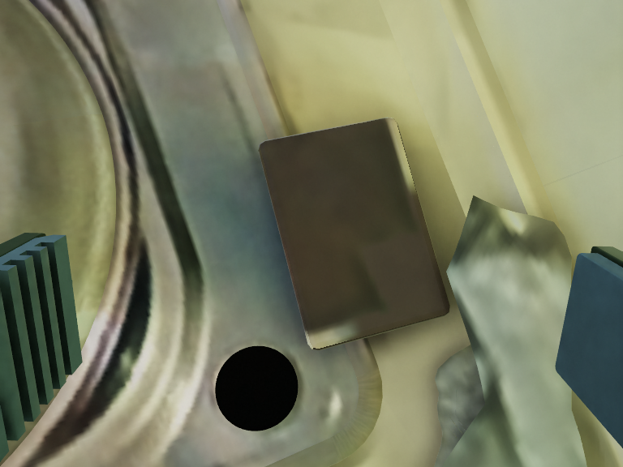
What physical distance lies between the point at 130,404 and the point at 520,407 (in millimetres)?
171

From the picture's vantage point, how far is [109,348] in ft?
0.719

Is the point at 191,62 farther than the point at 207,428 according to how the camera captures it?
Yes

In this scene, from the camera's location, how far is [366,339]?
23.5 cm

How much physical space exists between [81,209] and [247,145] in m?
0.083

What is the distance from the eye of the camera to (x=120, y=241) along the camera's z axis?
22.6 centimetres

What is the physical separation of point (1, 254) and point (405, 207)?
0.577 ft

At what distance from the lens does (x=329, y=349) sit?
0.766 ft

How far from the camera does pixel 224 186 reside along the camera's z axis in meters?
0.237

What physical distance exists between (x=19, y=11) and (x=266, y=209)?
0.485ft

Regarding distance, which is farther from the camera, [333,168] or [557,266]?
[333,168]

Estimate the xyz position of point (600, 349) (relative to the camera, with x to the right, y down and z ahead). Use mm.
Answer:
(44, 18, 73)

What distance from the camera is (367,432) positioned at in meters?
0.229

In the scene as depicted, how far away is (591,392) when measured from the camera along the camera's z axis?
7.5 centimetres

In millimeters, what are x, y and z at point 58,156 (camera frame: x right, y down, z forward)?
(-114, -35, 216)

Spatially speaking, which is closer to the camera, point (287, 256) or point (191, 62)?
point (287, 256)

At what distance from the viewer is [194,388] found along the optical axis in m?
0.222
